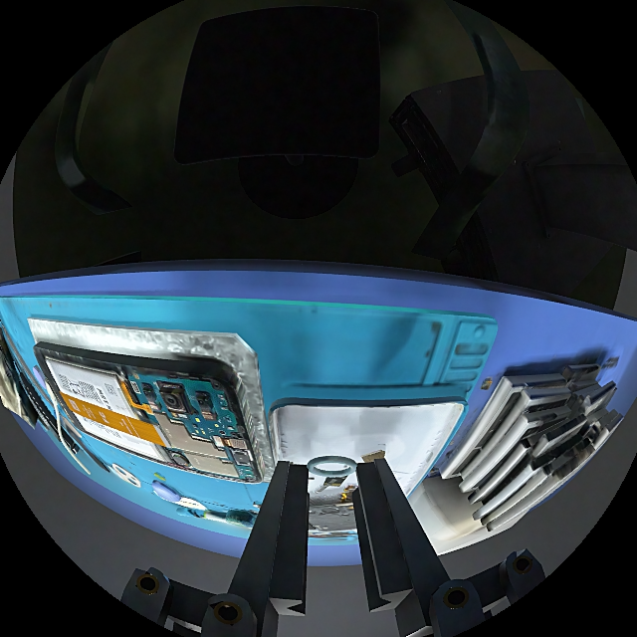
how do i move the hand so it points straight at the office chair seen at <246, 100>, left/right and up/down
Answer in a sentence.
For a straight-on approach to the office chair seen at <246, 100>, shift the end effector 11.5 centimetres to the left and 37.9 centimetres up.
what's the forward distance to the office chair seen at <246, 100> from the fingertips along the gripper's pointing direction
Answer in a sentence.
In the gripper's forward direction, the gap from the tips to the office chair seen at <246, 100> measures 20.4 centimetres.
